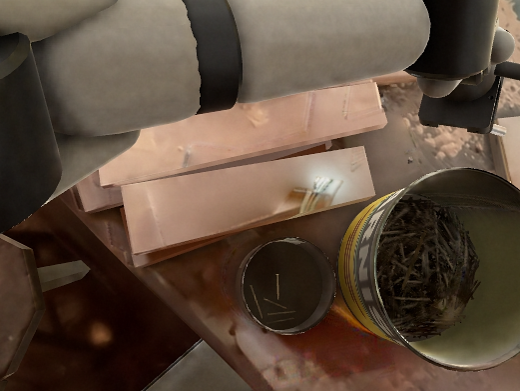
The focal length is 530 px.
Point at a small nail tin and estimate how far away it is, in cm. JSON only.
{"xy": [304, 280], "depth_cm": 58.4}
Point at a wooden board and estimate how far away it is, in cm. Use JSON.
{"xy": [157, 201], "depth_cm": 52.6}
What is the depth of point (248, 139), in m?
0.56
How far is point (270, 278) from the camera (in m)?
0.58
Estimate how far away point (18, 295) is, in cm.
69.2
